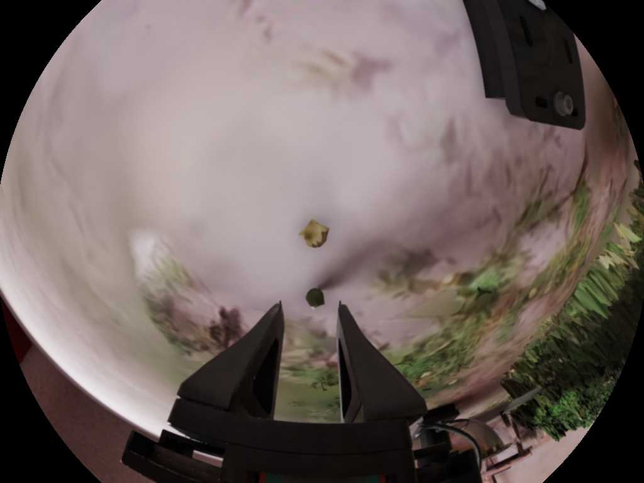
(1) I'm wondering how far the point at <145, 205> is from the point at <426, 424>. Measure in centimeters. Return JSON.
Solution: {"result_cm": 45.7}
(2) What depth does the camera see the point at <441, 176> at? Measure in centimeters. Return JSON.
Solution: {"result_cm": 10.1}
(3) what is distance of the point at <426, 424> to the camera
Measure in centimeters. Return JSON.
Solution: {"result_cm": 25.9}
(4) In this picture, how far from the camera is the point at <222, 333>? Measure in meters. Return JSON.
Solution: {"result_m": 0.161}
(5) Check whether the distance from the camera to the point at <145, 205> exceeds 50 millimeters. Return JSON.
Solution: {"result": true}
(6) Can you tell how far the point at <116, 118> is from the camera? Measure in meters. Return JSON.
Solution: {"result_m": 0.078}
